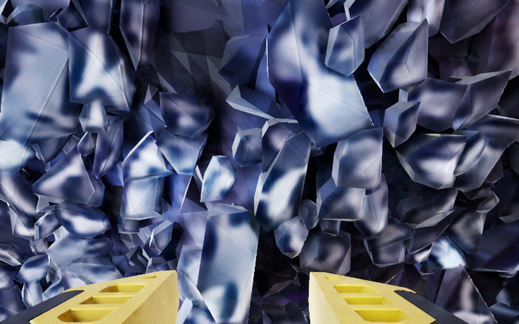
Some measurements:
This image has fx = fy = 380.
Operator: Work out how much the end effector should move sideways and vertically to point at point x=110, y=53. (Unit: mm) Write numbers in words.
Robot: left fifty-two millimetres, up eighty-two millimetres
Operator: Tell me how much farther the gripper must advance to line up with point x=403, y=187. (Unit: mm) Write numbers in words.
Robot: twenty-five millimetres
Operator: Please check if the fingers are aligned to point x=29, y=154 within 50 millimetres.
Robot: no
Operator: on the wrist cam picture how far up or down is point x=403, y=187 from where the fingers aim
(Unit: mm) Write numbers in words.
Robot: up thirty millimetres
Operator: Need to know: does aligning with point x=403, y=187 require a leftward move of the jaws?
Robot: no
